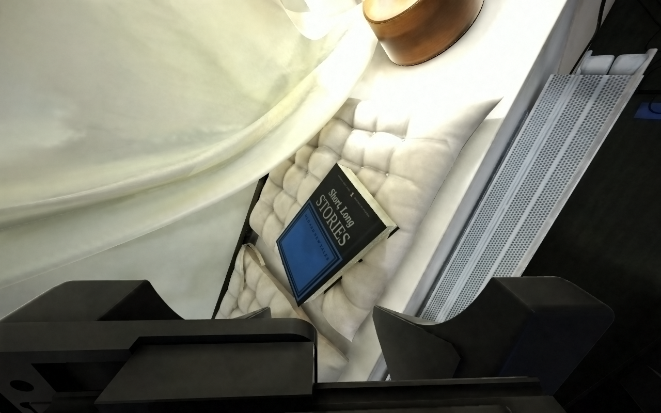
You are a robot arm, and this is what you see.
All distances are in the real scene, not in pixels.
### How much is the distance from the point at x=106, y=173 to the point at x=52, y=118?
4.2 inches

### How much is the distance from the point at x=210, y=81 to the point at x=613, y=406?
49.3 inches

### How much is the distance from the point at x=106, y=224 to the point at x=162, y=209?
1.8 inches

